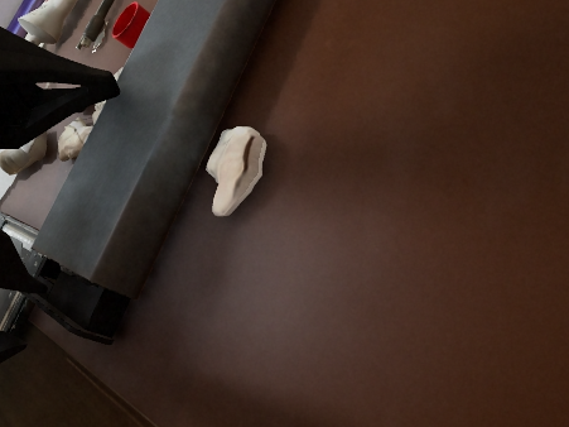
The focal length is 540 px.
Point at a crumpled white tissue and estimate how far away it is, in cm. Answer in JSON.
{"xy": [239, 158], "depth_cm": 23.3}
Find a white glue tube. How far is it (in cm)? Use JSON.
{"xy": [57, 3], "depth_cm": 53.9}
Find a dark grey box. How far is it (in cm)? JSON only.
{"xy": [143, 140], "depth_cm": 26.3}
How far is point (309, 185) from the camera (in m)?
0.211
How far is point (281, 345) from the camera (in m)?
0.186
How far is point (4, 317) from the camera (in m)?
0.330
